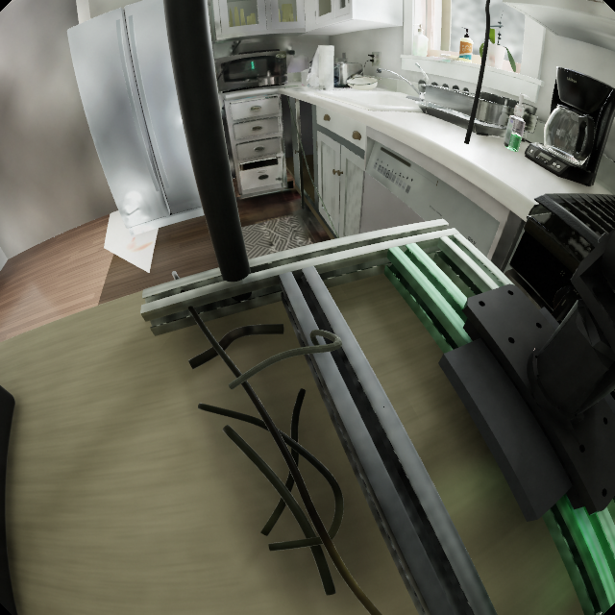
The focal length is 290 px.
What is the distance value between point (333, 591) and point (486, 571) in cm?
11.6

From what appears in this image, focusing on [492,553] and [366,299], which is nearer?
[492,553]

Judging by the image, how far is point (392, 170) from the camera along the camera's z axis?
2.695 ft

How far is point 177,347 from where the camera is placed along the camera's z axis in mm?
276

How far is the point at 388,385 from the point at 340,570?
0.508 feet

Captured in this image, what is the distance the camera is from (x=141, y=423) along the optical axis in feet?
0.719

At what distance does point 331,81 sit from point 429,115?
813 mm

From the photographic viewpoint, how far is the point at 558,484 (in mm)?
118

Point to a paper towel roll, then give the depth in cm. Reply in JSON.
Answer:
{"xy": [320, 68], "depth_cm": 128.5}

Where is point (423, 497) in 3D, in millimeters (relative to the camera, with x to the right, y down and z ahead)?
(71, 116, 145)

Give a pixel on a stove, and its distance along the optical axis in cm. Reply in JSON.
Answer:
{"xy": [568, 200], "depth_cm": 33.4}

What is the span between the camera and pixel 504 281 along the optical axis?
0.271 meters

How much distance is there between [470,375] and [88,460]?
1.073 ft

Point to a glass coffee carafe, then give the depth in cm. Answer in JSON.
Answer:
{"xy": [564, 131], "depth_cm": 44.7}

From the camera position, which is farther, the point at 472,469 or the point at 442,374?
the point at 442,374

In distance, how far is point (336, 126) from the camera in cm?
122.3

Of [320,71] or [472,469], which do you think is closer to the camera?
[472,469]

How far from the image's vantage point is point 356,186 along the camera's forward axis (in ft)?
4.154

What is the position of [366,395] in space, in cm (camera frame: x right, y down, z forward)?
(4.2, 6.2, 19.8)

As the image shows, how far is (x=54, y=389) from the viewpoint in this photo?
0.773 feet

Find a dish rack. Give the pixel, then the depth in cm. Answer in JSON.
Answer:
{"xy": [434, 95], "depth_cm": 77.1}
